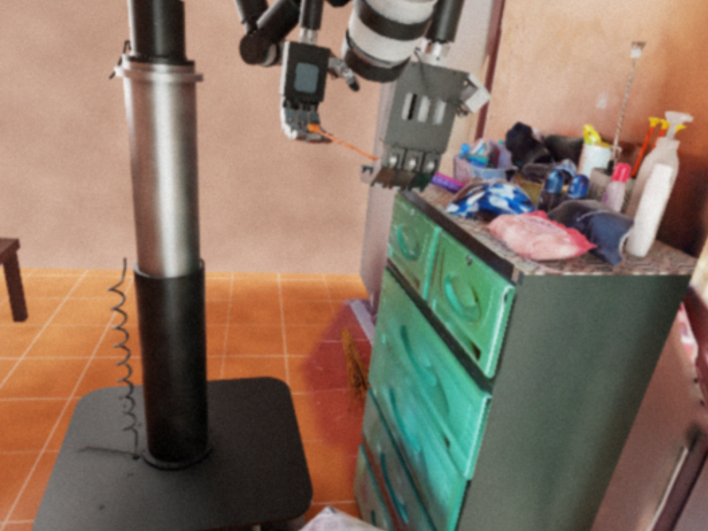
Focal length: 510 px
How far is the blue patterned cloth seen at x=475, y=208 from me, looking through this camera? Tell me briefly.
The range from the camera to the blue patterned cloth seen at x=475, y=208 is 1.017 m.
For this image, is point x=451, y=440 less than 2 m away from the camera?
Yes.
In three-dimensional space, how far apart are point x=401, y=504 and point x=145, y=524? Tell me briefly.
Straight-line distance, point x=401, y=504 to point x=145, y=524: 0.630 m.
